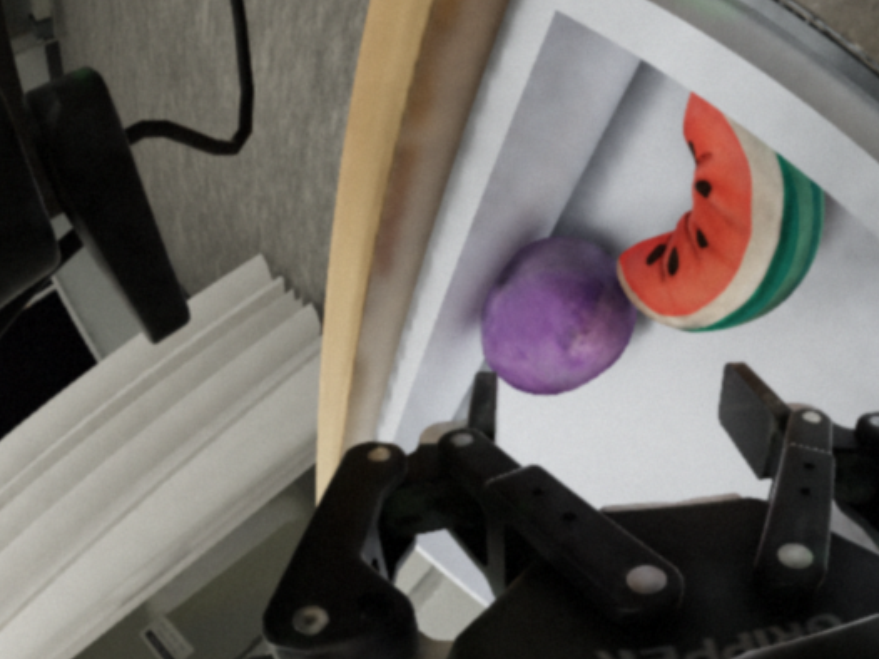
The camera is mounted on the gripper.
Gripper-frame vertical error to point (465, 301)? 0.4 inches up
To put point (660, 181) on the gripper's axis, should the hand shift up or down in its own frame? up
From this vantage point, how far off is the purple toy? 8.5 inches
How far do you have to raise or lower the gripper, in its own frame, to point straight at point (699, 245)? 1.7 inches up
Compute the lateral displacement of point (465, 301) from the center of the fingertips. 2.0 inches left
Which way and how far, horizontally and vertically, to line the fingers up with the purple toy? 0.8 inches left and 0.3 inches up
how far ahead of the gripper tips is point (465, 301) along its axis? 2.3 inches
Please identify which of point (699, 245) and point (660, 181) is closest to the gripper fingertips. point (699, 245)
